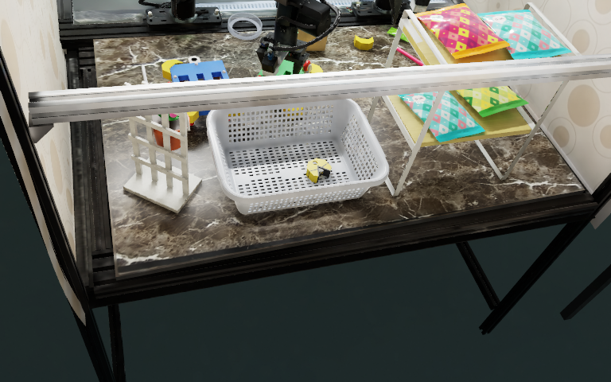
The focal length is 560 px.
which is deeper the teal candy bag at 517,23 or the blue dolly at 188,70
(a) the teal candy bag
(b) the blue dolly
(b)
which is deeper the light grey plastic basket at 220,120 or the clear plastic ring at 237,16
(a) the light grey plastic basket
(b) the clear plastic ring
(b)
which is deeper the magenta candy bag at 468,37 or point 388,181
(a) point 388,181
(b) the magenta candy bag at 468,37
(a)
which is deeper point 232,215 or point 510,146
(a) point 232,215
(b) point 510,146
(b)
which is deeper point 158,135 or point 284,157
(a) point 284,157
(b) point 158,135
(a)
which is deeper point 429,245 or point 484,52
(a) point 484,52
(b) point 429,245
(b)
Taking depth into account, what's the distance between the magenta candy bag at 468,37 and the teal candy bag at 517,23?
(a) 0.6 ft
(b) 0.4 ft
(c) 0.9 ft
(b)
